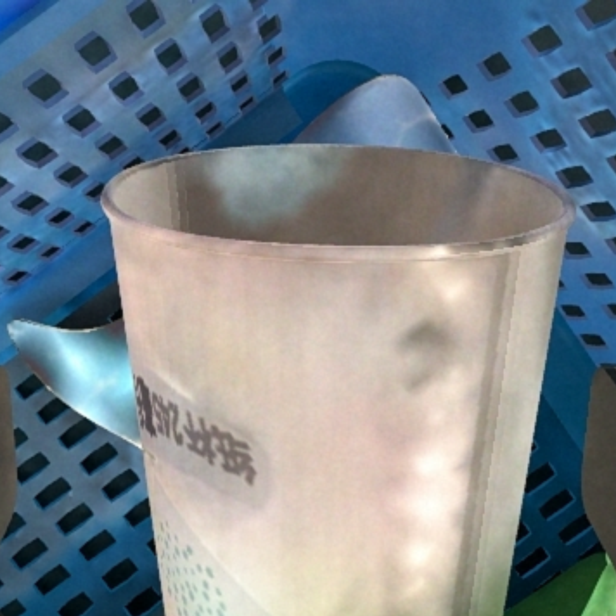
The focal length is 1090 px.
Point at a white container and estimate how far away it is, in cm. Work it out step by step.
Location: (279, 438)
Edge pixels: (133, 383), (541, 383)
Apparent span = 541 - 133 = 408 px
Actual span ≈ 6.0 cm
Depth = focal length · actual span / apparent span = 1090 · 6.0 / 408 = 16.0 cm
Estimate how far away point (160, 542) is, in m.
0.17
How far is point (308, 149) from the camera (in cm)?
19.8
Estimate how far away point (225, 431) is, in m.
0.15
